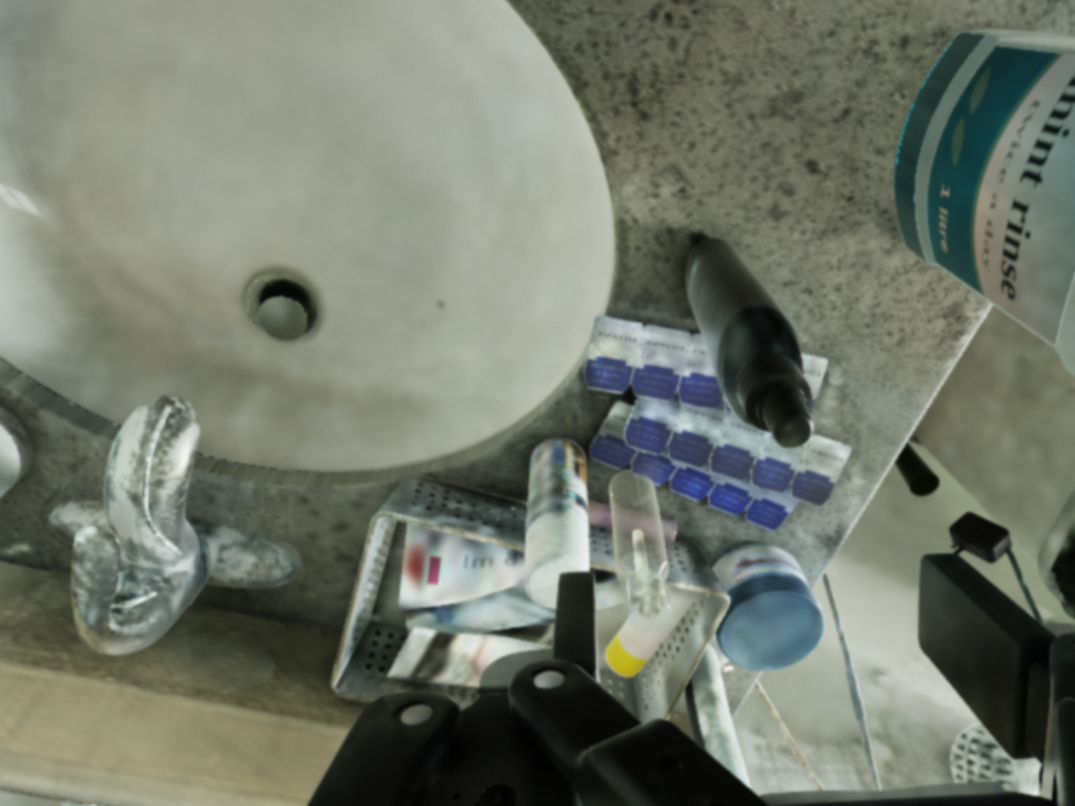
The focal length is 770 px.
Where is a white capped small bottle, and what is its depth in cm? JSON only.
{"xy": [568, 485], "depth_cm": 44.1}
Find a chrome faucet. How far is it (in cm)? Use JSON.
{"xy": [133, 492], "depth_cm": 40.2}
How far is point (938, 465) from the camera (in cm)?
133.1
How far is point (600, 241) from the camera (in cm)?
46.9
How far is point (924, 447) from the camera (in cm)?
138.7
